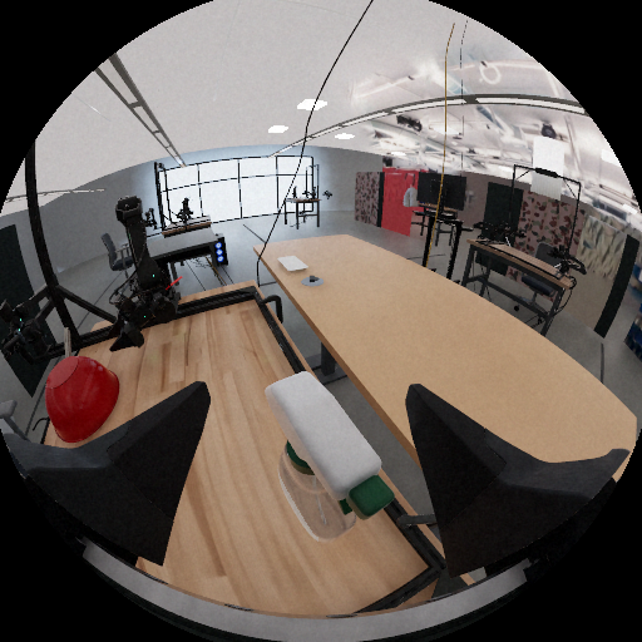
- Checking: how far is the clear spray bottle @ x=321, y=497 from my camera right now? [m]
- Roughly 0.151m
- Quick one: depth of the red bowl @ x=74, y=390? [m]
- Roughly 0.282m
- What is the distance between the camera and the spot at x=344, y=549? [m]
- Roughly 0.207m
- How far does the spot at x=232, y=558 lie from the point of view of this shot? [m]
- Roughly 0.183m
